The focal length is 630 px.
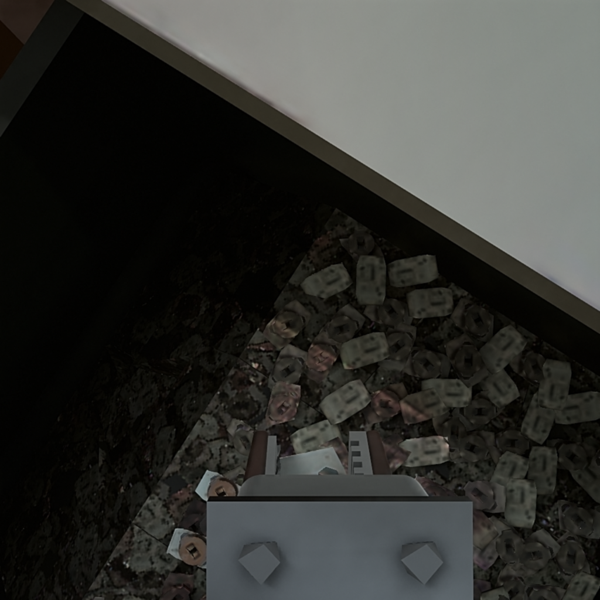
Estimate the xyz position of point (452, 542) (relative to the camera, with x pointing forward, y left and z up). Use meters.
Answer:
(0.064, -0.015, -0.025)

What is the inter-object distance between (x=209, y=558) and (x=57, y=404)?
1.691 ft

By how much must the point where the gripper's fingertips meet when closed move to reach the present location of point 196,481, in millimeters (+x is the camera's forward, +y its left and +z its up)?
(237, 69, -71)

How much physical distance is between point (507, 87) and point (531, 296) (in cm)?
28.5

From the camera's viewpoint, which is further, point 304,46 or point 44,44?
point 44,44

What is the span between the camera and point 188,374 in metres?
0.427

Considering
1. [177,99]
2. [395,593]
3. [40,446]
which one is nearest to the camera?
[395,593]

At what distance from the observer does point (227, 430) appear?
1.302 ft

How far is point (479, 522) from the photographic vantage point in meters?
0.389

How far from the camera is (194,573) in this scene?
15.46 inches

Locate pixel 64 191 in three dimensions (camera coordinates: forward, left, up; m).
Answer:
(0.389, 0.145, 0.067)

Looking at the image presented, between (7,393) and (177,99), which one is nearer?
(177,99)

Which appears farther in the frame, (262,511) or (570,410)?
(570,410)

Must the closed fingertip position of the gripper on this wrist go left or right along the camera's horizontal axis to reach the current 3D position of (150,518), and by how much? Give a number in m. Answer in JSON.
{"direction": "left", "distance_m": 0.097}

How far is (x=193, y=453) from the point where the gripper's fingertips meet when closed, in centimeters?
25.4

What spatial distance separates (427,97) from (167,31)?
6.3 centimetres

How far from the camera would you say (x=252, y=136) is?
44.8 cm

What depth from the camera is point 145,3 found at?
0.148m

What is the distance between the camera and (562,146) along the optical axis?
14.7cm

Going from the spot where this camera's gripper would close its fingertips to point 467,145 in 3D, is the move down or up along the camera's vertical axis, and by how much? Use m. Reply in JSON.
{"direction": "up", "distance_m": 0.079}

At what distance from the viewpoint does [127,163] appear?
0.441 meters

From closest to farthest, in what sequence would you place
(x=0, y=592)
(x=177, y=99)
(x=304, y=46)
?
(x=304, y=46) → (x=177, y=99) → (x=0, y=592)

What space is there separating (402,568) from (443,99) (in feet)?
0.372

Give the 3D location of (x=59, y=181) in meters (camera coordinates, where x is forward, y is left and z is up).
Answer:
(0.379, 0.144, 0.071)

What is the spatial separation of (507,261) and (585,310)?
0.022 meters

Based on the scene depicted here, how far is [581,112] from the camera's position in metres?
0.147

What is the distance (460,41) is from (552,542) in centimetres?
34.0
